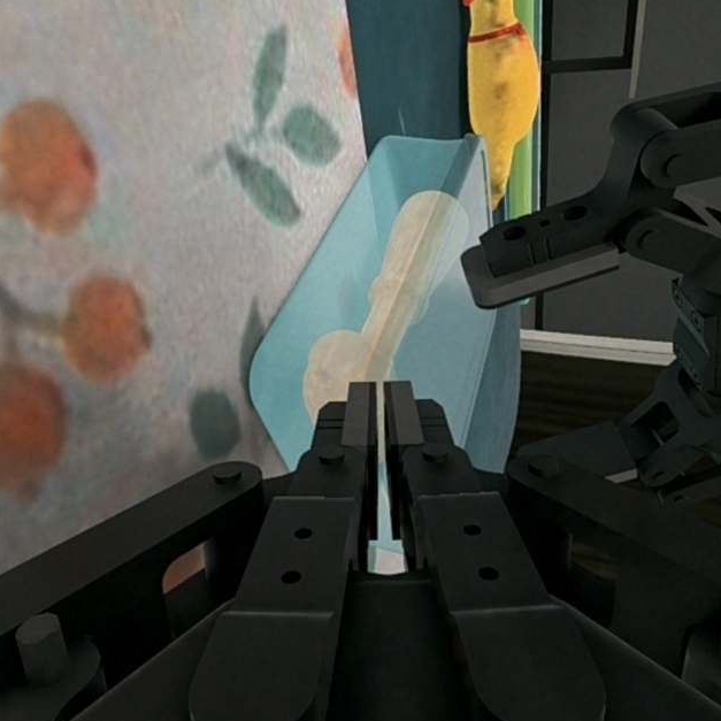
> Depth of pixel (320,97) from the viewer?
Approx. 20.2cm.
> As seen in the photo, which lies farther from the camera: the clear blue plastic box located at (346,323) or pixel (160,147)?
The clear blue plastic box located at (346,323).
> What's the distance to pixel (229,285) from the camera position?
Approx. 16.6cm.
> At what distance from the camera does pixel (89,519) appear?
Approx. 12.9cm.
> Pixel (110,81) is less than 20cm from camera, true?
Yes.
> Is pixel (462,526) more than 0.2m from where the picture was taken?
No.
